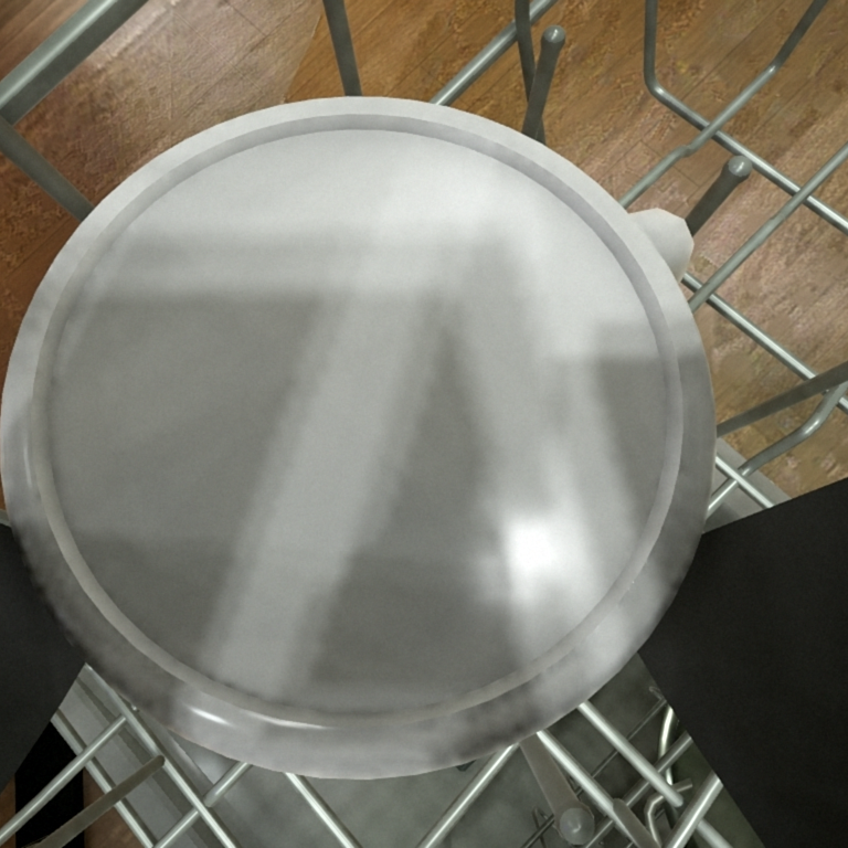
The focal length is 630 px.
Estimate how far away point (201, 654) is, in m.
0.060
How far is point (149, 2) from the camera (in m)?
0.921
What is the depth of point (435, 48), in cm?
86.0
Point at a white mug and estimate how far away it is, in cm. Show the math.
Position in the image: (466, 488)
Edge pixels: (357, 97), (357, 779)
Size in the image = 779 - 97 = 682 px
Physical size ~ 7.5 cm
Depth = focal length * physical size / size in the image = 630 * 7.5 / 682 = 6.9 cm
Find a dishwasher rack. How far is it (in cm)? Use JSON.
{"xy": [837, 380], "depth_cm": 11.5}
